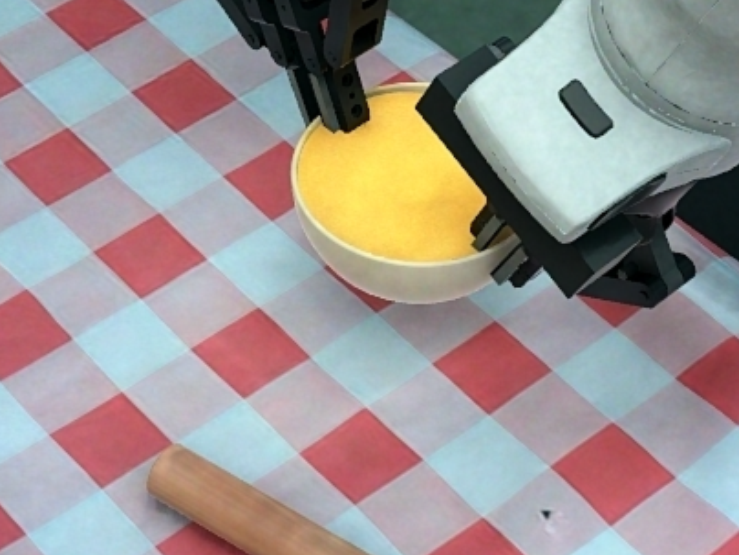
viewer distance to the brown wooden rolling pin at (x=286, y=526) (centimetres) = 90.2
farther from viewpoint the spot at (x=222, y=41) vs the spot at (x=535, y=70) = spot at (x=222, y=41)
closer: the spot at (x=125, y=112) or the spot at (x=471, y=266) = spot at (x=471, y=266)
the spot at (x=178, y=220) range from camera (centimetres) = 105.7
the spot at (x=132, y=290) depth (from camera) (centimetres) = 102.7
